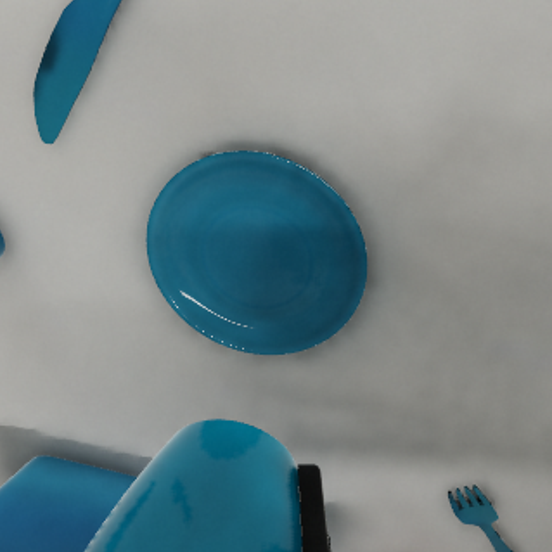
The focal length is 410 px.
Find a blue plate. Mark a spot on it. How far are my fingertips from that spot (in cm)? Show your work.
Where the fingertips would meet: pixel (294, 487), depth ≈ 12.4 cm
Blue plate: pixel (269, 244), depth ≈ 17.9 cm
Ahead = object depth - fingertip depth = 17.9 - 12.4 = 5.5 cm
Right of the fingertips ≈ -1.0 cm
Down from the fingertips ≈ -8.0 cm
Total distance = √(ahead² + right² + down²) = √(5.5² + (-1.0)² + (-8.0)²) = 9.8 cm
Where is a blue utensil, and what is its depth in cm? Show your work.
Location: (68, 59)
Opposite edges: (48, 41), (93, 62)
Apparent span = √((93 - 48)² + (62 - 41)²) = 50 px
Real span ≈ 1.8 cm
Depth = focal length × real span / apparent span = 410 × 1.8 / 50 = 14.8 cm
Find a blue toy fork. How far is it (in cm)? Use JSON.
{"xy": [478, 511], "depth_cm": 25.2}
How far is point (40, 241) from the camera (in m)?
0.201
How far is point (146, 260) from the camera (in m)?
0.198
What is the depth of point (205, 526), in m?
0.085
